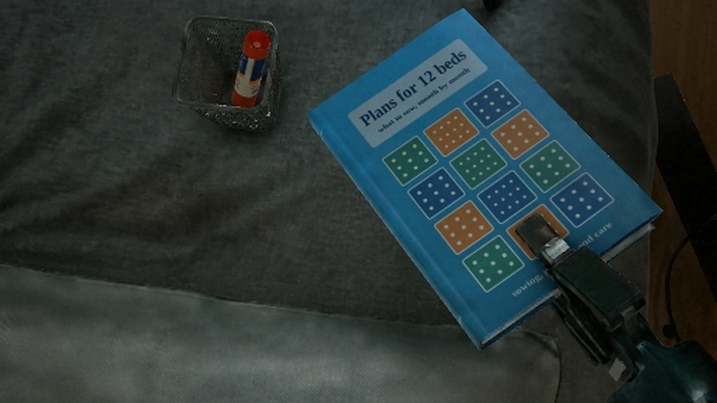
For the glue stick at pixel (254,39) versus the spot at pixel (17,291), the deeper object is the glue stick at pixel (254,39).
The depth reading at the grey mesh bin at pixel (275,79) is 77.8 centimetres.
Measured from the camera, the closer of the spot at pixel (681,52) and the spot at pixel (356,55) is the spot at pixel (356,55).
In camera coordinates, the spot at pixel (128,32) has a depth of 85.8 centimetres.
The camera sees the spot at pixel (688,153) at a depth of 114.7 centimetres.
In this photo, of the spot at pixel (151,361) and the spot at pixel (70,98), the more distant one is the spot at pixel (70,98).
